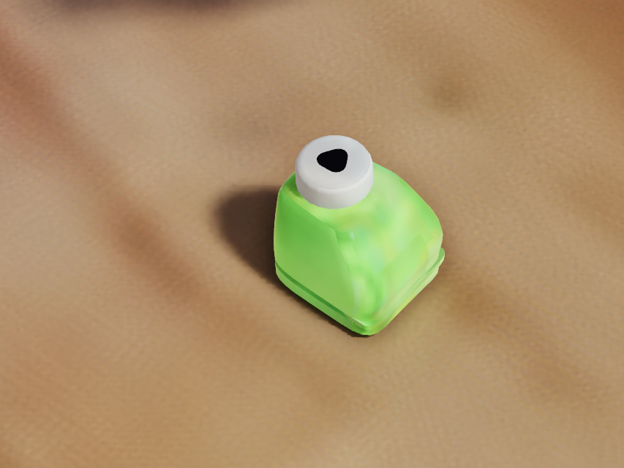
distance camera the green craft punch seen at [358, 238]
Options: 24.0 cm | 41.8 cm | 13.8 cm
41.8 cm

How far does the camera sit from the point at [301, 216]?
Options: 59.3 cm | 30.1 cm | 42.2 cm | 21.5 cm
42.2 cm

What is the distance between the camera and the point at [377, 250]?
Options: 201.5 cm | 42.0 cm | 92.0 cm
42.0 cm

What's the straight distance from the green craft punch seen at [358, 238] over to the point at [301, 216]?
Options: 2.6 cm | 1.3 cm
1.3 cm

